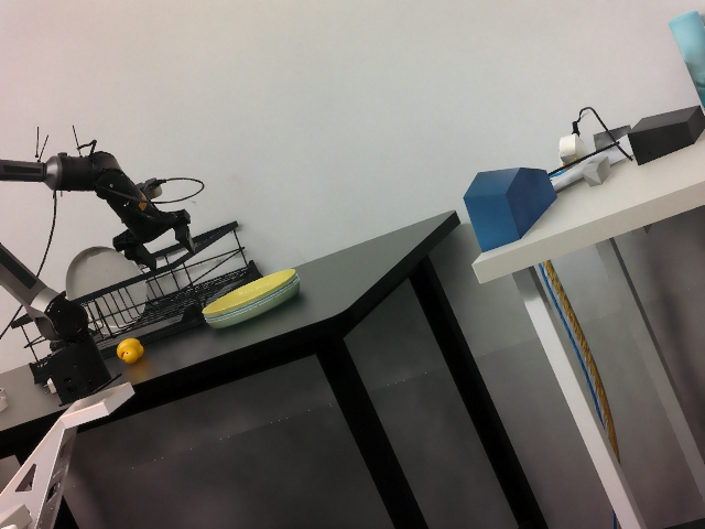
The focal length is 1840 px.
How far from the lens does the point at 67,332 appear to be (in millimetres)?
2983

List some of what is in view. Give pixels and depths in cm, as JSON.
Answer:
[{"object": "black dish rack", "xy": [225, 230], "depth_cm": 361.4}, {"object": "small grey block", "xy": [599, 165], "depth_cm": 304.7}, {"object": "yellow plate", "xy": [214, 308], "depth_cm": 334.8}, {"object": "pale green plate", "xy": [295, 290], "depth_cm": 326.4}, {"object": "yellow rubber duck", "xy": [128, 355], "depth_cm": 333.0}, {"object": "blue container", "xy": [492, 216], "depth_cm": 288.0}]

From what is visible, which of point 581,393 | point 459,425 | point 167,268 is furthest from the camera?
point 459,425

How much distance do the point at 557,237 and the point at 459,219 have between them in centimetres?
66.4

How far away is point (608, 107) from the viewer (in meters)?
3.323

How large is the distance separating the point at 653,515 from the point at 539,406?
30.4 centimetres

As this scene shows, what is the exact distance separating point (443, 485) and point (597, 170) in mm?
920

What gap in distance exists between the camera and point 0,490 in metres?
4.106

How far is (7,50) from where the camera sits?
3.743 meters

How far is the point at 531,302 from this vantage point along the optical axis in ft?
9.432

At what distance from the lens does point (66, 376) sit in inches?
117.68

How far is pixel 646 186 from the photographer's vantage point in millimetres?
2843

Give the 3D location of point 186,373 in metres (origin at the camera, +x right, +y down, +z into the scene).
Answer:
(-0.277, 0.182, 3.071)

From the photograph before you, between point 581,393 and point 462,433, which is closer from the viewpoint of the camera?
point 581,393

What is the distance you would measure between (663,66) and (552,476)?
85.2 centimetres

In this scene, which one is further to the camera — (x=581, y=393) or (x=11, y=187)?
(x=11, y=187)

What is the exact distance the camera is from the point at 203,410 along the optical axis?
3843 mm

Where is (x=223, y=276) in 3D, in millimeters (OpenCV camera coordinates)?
(-261, 23, 3695)
